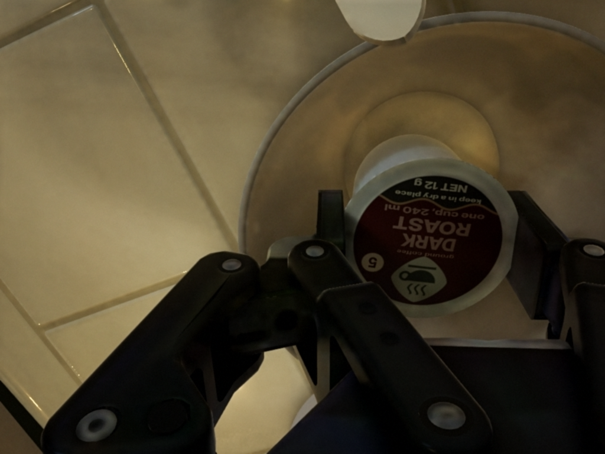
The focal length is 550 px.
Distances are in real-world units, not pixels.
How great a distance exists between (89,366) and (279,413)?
9.5 centimetres

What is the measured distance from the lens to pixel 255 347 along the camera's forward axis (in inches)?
4.84

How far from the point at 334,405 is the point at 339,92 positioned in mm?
109

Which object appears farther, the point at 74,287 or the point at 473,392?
the point at 74,287

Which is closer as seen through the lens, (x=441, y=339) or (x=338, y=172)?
(x=441, y=339)

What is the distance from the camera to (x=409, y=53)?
0.162 metres

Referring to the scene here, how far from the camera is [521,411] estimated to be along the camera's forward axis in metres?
0.082

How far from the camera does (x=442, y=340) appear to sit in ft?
0.327

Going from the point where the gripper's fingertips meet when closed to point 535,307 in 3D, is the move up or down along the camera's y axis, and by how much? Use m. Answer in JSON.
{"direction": "down", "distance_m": 0.024}

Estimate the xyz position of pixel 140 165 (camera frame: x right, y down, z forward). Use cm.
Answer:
(-6.4, -2.4, 21.5)

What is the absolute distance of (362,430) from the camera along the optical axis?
80 mm

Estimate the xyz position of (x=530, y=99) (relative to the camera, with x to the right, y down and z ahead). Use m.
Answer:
(0.074, -0.041, 0.177)

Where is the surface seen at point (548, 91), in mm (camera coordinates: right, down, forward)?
(76, -42, 169)

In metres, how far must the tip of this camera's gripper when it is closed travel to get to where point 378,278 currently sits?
0.026

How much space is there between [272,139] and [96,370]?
0.077m

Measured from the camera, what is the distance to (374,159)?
17.0 centimetres

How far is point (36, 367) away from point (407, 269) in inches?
7.84

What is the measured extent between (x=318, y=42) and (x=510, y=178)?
86 mm

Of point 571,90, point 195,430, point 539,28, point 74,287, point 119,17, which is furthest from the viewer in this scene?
point 74,287

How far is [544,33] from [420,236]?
2.36 inches

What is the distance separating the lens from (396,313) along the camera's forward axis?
94 millimetres

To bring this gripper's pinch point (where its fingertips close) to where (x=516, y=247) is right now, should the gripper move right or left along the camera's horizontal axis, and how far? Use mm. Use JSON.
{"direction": "right", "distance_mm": 23}

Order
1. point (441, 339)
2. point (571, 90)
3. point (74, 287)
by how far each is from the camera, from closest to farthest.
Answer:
point (441, 339) < point (571, 90) < point (74, 287)

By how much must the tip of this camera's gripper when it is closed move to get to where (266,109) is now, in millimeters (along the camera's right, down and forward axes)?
(-49, -40, 33)

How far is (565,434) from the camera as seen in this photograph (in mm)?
78

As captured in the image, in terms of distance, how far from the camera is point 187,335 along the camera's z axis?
96 millimetres

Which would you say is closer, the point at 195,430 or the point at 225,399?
the point at 195,430
